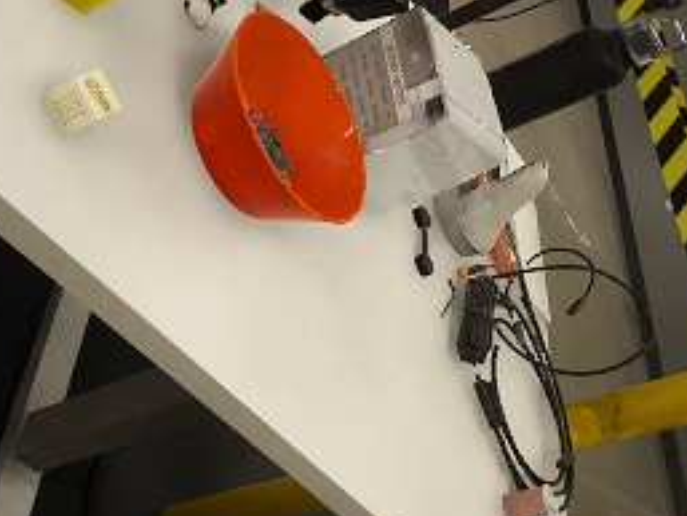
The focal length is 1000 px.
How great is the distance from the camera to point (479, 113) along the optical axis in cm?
89.8

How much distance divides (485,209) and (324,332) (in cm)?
34.9

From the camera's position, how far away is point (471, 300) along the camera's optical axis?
107.2 cm

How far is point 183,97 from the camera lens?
2.439 ft

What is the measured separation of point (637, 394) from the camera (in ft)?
4.312

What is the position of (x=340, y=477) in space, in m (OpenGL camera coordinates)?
(-0.003, -0.164, -0.759)

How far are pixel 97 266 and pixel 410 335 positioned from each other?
422mm

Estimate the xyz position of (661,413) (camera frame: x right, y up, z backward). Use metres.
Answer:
(0.395, -0.192, -1.294)

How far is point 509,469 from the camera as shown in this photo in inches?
41.02

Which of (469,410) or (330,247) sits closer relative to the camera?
(330,247)

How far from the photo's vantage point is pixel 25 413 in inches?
58.49

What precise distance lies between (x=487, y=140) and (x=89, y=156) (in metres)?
0.401

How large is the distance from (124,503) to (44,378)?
0.813 ft

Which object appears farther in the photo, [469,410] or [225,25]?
[469,410]

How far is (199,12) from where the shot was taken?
2.574 feet

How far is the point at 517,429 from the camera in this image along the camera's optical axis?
3.646ft
